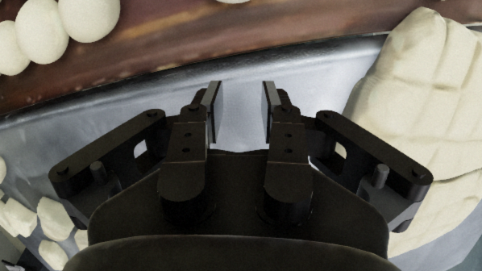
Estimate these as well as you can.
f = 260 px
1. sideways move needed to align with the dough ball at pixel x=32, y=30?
175 millimeters to the left.
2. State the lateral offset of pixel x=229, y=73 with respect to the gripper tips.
13 millimeters to the left.
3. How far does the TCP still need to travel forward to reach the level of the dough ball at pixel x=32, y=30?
25 millimeters.
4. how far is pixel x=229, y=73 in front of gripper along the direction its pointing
69 millimeters.
